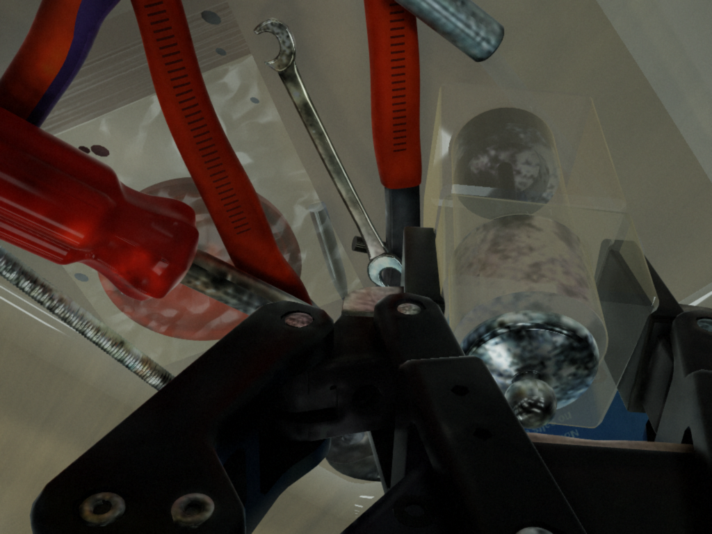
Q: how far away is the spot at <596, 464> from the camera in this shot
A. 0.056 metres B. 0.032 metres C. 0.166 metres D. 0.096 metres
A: D
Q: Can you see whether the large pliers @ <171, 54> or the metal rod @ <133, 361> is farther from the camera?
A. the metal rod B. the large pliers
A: A
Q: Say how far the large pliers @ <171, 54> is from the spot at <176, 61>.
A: 0.002 metres.
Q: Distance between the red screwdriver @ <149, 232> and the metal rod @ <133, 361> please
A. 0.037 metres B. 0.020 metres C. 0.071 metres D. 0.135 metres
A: C
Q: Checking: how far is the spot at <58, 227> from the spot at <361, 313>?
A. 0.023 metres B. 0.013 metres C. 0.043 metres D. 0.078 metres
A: D
